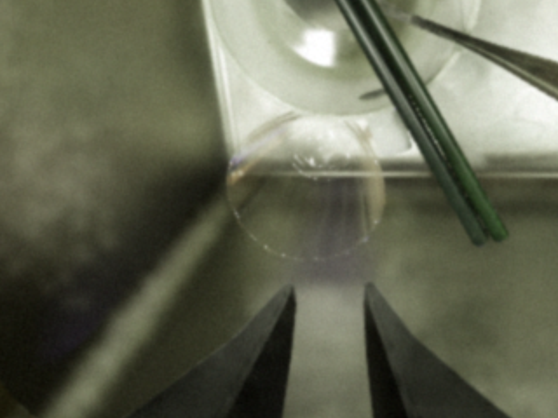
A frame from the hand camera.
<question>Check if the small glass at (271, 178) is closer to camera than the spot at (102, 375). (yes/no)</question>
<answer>No.</answer>
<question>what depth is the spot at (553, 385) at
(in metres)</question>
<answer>It's about 0.148 m away.</answer>
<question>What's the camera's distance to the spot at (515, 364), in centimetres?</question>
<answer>Approximately 15.7 cm.</answer>
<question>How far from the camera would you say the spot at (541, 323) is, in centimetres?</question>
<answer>16.6 cm from the camera.</answer>
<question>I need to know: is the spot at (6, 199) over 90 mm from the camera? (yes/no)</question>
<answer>Yes.</answer>
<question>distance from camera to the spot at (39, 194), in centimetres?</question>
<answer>Roughly 15.3 cm from the viewpoint.</answer>
